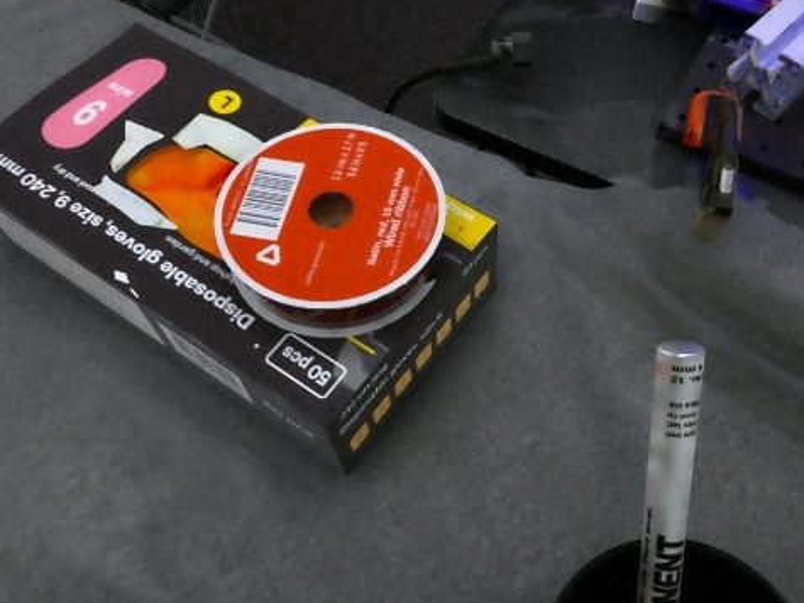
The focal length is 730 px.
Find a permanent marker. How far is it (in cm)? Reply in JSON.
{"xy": [679, 378], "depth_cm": 19.5}
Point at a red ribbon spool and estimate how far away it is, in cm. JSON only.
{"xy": [322, 188], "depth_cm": 32.0}
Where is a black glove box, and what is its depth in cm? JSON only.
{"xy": [136, 231], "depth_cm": 33.7}
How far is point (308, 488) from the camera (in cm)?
34.4
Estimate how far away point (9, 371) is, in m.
0.368
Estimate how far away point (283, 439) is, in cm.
35.5
